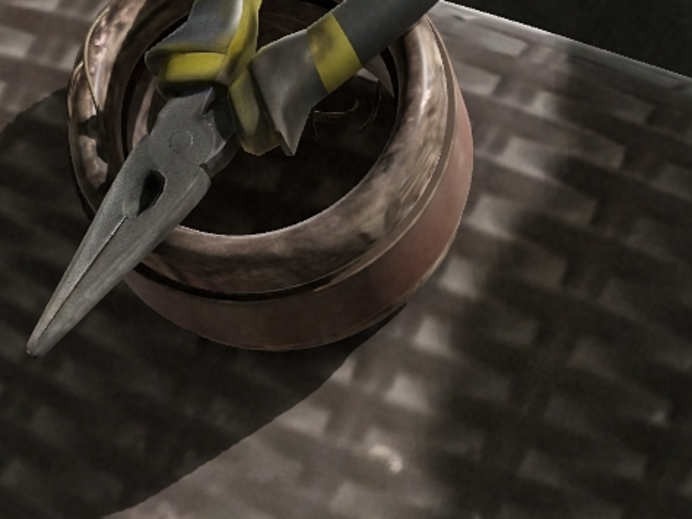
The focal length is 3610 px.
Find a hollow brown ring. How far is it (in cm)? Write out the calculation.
Position in the image: (412, 181)
Edges: (205, 338), (467, 113)
Span in pixels = √((467 - 205)² + (338 - 113)²) = 345 px
Physical span ≈ 8.9 cm
Depth = focal length × physical span / span in pixels = 3610 × 8.9 / 345 = 93.1 cm
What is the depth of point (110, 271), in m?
0.890
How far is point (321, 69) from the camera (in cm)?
89.4
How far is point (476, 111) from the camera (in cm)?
96.8
